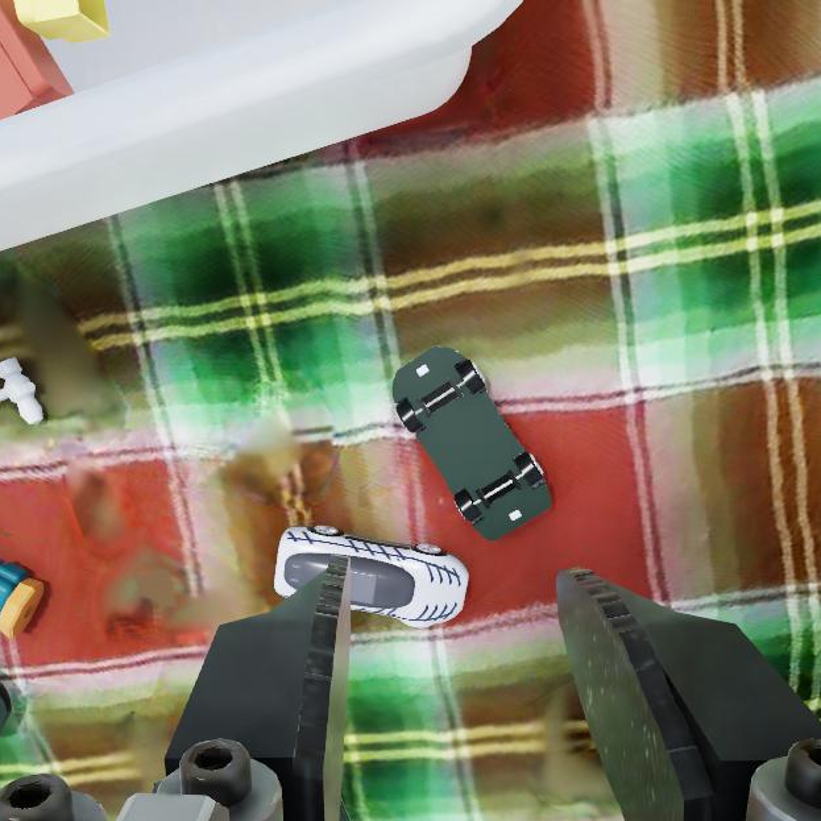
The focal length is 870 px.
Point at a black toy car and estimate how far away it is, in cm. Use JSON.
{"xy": [447, 402], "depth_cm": 26.8}
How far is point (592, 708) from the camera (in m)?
0.108
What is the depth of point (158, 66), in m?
0.143
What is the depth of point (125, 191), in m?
0.241
